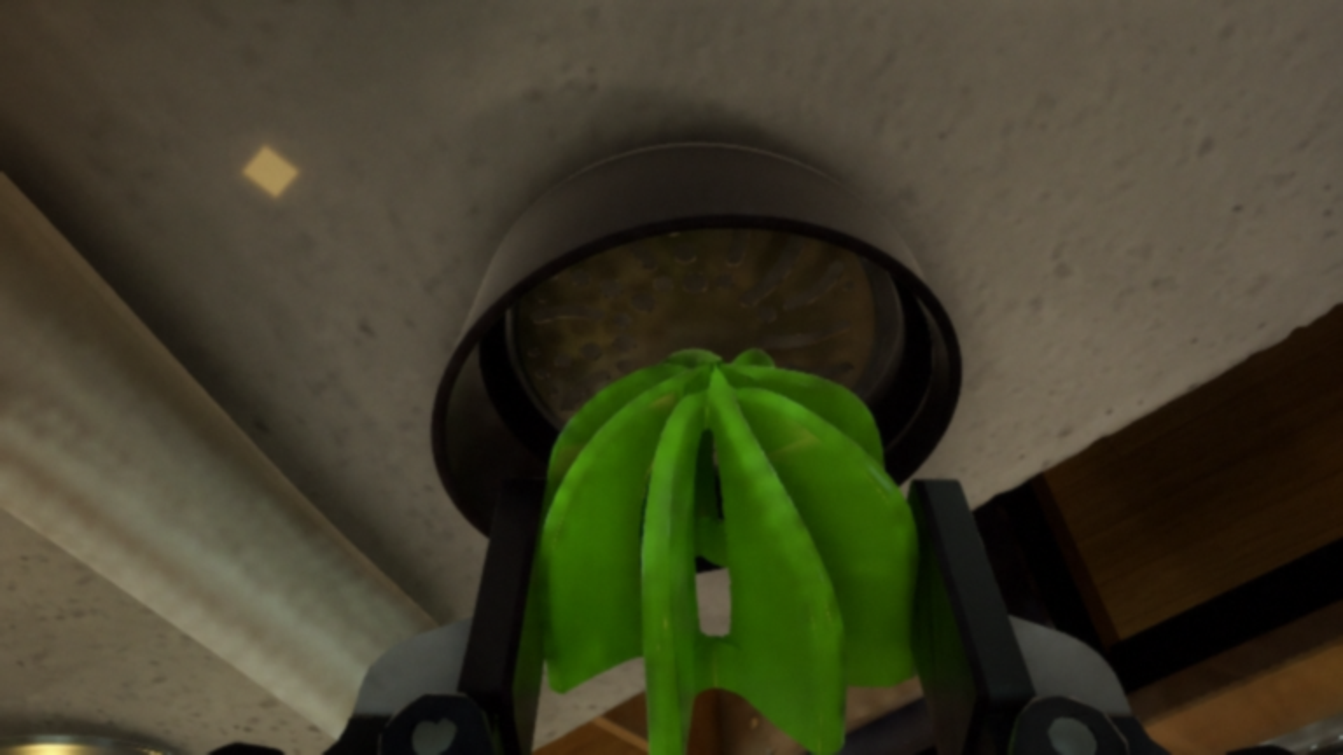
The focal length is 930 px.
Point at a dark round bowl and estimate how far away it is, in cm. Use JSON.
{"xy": [716, 187], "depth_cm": 13.8}
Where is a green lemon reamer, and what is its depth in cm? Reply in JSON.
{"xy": [621, 579], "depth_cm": 13.6}
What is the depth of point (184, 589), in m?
0.172
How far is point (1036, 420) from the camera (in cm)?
20.0
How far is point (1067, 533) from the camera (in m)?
0.770
